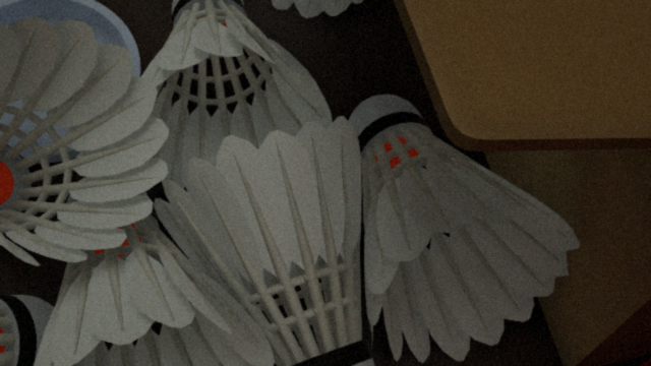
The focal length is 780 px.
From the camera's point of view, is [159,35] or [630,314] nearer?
[630,314]

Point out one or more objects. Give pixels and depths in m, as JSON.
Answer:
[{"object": "shuttlecock", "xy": [118, 136], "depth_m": 0.196}]

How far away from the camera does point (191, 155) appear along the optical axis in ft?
0.776

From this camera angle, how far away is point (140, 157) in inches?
7.55

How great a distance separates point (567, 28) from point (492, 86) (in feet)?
0.060

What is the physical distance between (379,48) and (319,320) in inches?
4.53

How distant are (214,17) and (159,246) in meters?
0.071

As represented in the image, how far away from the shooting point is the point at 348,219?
0.644ft

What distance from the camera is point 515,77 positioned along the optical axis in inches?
4.15

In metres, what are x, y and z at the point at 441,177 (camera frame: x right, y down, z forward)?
(0.029, -0.001, 0.195)

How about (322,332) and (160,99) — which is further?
(160,99)

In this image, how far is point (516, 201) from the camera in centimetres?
18.6

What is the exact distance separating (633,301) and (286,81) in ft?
0.375

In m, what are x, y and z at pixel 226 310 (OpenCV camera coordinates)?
(-0.023, 0.030, 0.185)

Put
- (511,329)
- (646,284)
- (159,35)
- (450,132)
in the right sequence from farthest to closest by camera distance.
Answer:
(159,35), (511,329), (646,284), (450,132)

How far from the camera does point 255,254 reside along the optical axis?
0.186 metres

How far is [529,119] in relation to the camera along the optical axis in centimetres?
10.2

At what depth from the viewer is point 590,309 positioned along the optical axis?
0.194m
